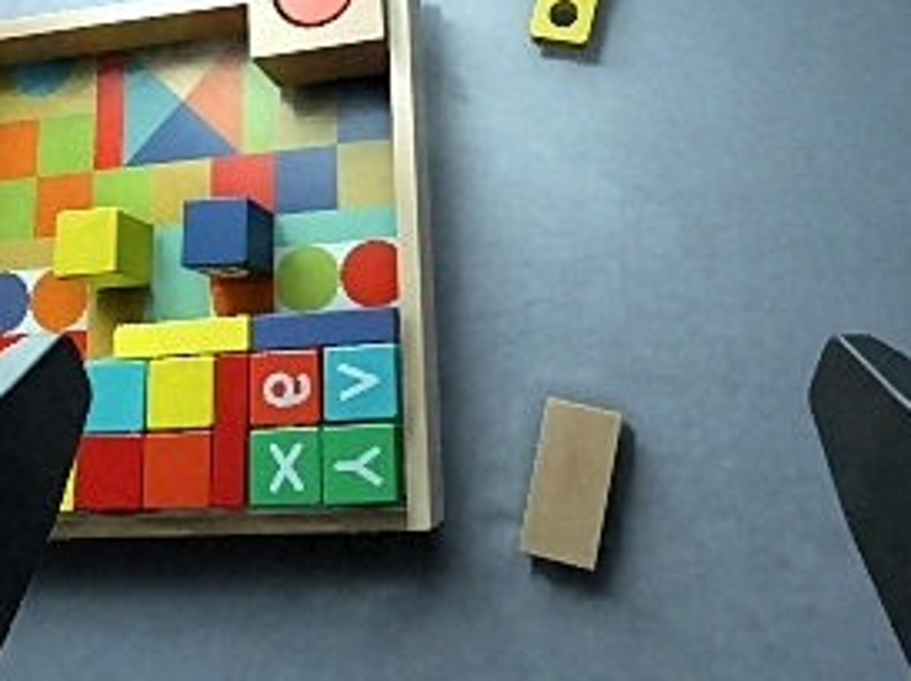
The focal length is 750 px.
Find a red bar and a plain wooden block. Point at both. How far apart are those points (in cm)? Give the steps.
Red bar: at (231, 402), depth ≈ 29.4 cm
Plain wooden block: at (588, 445), depth ≈ 28.8 cm
Difference across the image ≈ 14.1 cm
Depth difference = 29.4 - 28.8 = 0.6 cm
Straight-line distance = sqrt(difference across the image^2 + depth difference^2) = sqrt(14.1^2 + 0.6^2) = 14.1 cm
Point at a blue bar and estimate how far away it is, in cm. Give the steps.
Pixel: (312, 328)
Edges: (250, 333), (400, 325)
Size in the image = sqrt((400 - 250)^2 + (333 - 325)^2) = 150 px
True size ≈ 6.1 cm
Depth = focal length * true size / size in the image = 750 * 6.1 / 150 = 30.5 cm
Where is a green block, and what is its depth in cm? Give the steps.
Pixel: (378, 455)
Edges: (324, 466), (406, 461)
Size in the image = sqrt((406 - 324)^2 + (466 - 461)^2) = 82 px
True size ≈ 3.1 cm
Depth = focal length * true size / size in the image = 750 * 3.1 / 82 = 28.4 cm
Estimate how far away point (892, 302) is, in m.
0.291
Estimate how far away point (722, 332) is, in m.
0.300
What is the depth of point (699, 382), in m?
0.298
